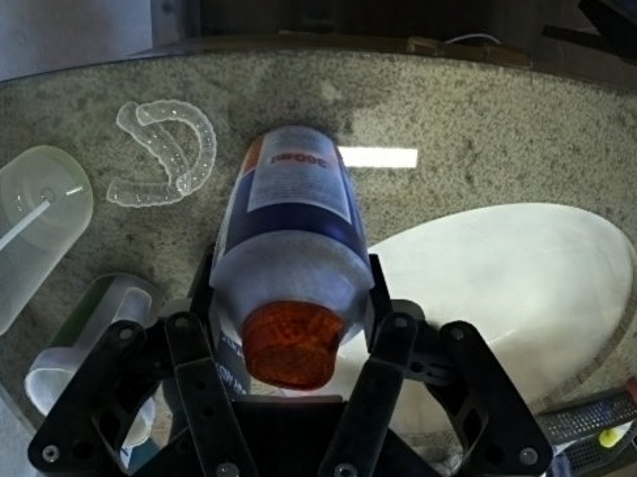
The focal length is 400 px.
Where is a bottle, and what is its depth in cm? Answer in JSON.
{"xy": [296, 238], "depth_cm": 13.2}
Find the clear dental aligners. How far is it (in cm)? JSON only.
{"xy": [139, 192], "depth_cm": 24.9}
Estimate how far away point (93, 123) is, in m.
0.233
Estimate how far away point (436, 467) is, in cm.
42.8
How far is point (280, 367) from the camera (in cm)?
12.4
